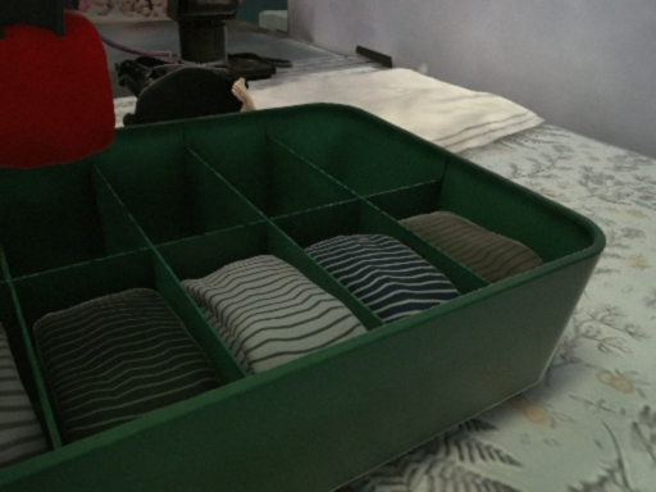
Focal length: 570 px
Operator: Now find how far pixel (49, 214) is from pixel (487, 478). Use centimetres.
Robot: 28.2 centimeters
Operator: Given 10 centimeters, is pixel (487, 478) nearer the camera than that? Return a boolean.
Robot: false
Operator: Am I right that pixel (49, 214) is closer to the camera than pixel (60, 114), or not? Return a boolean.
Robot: false
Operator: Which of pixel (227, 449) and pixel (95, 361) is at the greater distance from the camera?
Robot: pixel (95, 361)
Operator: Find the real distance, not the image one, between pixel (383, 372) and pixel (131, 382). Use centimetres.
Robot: 8.8 centimeters
